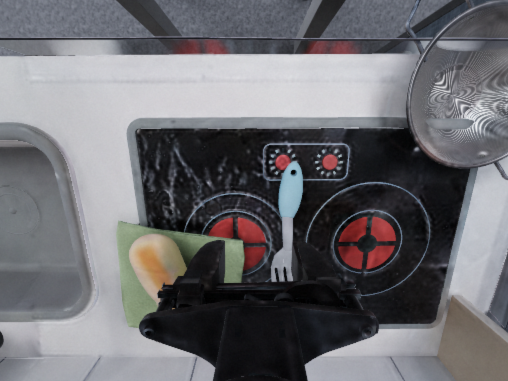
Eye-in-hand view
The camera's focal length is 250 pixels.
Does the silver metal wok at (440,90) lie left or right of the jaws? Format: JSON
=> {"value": "right"}
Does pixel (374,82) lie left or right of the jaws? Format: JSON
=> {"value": "right"}
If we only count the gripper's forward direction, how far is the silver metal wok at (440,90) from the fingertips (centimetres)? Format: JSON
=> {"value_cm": 4.6}
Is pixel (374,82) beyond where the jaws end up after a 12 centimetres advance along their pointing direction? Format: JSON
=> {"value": false}
